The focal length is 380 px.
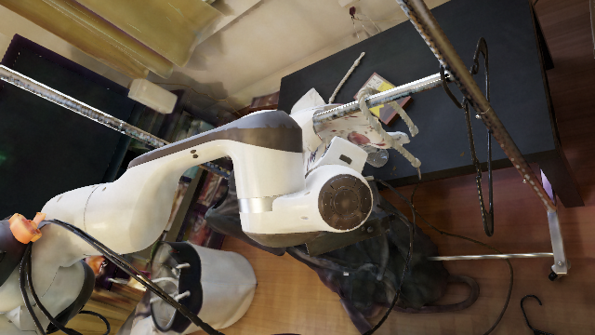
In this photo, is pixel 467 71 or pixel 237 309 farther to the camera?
pixel 237 309

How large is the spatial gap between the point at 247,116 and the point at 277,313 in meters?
1.458

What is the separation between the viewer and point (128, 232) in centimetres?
52.9

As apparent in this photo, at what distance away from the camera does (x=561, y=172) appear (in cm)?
94.2

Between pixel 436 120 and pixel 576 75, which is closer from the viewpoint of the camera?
pixel 436 120

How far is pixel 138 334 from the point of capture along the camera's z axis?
6.730ft

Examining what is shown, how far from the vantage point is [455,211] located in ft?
4.537

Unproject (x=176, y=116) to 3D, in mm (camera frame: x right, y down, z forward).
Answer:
(-629, -263, 1975)

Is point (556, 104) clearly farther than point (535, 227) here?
Yes

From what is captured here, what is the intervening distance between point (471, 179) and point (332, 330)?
31.66 inches

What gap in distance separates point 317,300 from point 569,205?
0.993 meters

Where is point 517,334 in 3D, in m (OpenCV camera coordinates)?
(0.653, 0.496, 1.131)

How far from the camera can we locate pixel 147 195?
531 millimetres

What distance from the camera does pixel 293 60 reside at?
82.40 inches

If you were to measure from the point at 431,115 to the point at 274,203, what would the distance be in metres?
0.732

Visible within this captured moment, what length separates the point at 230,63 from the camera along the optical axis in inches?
84.83

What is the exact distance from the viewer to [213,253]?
1901mm
